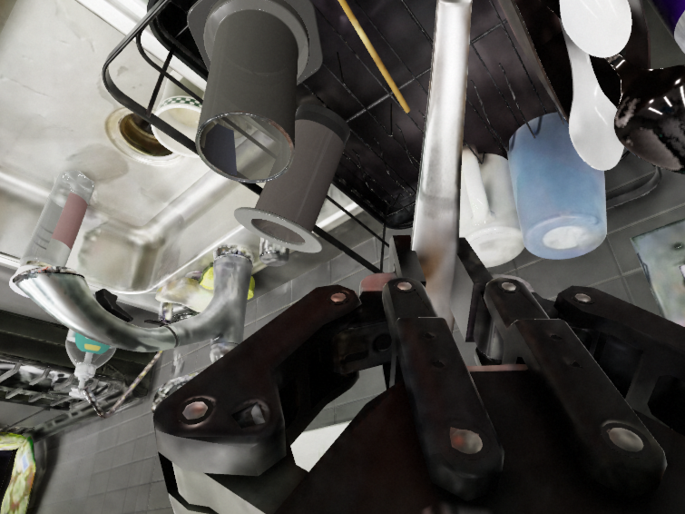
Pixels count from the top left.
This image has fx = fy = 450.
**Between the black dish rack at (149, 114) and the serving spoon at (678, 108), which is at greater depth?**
The black dish rack, I'd say.

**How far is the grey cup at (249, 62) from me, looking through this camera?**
The depth is 298 millimetres.

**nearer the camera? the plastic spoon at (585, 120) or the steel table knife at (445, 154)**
The closer one is the steel table knife.

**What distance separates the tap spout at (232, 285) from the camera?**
Close to 672 millimetres.

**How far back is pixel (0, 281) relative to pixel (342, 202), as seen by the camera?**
Around 157 millimetres deeper.

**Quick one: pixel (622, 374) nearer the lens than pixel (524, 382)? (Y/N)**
N

